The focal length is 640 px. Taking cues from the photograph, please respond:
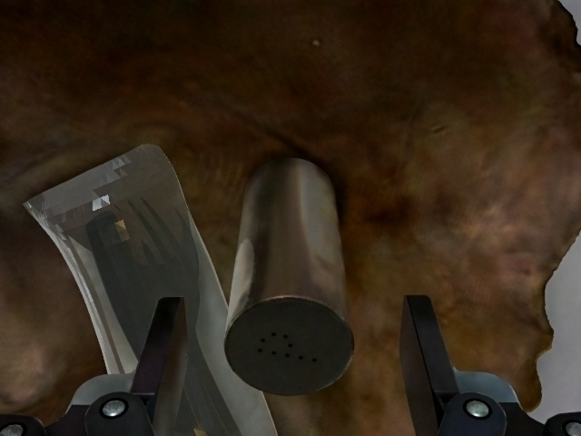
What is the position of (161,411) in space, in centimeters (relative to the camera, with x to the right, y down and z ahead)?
(-2.8, 4.2, 14.0)

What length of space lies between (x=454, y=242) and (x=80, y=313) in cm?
13.7

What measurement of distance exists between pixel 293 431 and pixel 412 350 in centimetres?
12.2

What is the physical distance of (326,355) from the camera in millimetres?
161

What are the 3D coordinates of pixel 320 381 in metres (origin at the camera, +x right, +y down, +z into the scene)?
(0.008, 0.042, 0.166)

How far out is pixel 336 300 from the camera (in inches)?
6.26

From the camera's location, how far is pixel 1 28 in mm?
172

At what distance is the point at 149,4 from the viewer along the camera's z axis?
0.581 ft

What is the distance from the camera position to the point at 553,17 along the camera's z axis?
0.568 feet

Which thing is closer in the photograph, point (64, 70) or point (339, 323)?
point (339, 323)

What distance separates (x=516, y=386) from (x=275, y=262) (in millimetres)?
113

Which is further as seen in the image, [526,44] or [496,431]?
[526,44]

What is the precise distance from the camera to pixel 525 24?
176 mm

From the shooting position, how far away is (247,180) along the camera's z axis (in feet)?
0.746

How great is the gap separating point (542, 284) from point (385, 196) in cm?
5.9

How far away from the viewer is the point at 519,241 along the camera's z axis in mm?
208

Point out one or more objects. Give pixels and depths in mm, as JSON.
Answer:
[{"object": "silver cylinder", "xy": [300, 272], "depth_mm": 162}]

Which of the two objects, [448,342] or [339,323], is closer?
[339,323]
